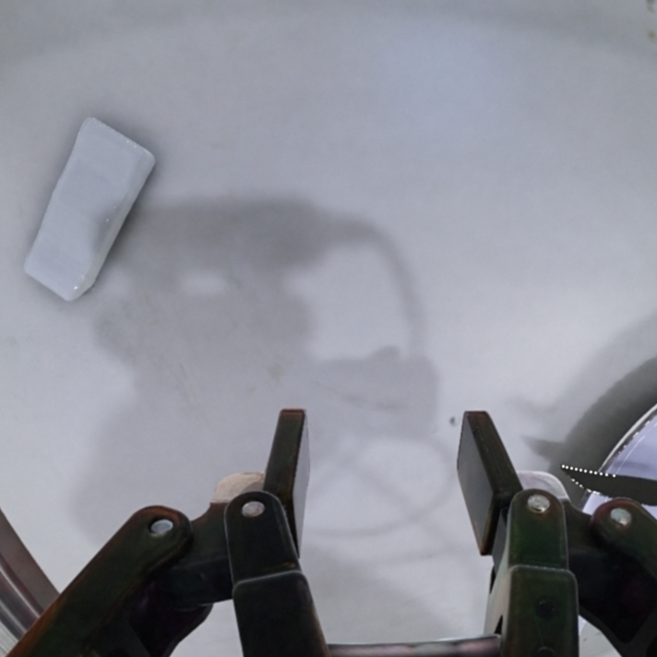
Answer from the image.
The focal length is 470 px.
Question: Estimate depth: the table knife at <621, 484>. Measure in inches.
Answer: 7.5

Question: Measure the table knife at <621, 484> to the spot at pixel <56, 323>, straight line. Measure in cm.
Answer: 28.6

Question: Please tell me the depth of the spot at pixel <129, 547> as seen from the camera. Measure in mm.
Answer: 76

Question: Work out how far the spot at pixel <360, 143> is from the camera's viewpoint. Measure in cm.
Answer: 17.4

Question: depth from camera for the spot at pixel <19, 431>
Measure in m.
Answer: 0.232

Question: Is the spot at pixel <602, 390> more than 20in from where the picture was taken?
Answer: no

